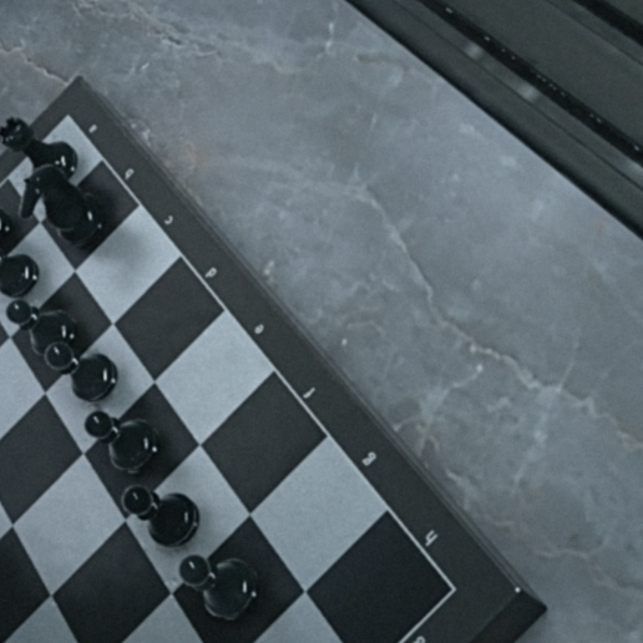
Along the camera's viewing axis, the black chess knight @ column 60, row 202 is 19.9 inches out.
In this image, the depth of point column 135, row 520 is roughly 17.8 inches.
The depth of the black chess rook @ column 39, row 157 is 20.8 inches.
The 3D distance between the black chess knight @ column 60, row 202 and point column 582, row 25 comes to 7.2 inches.
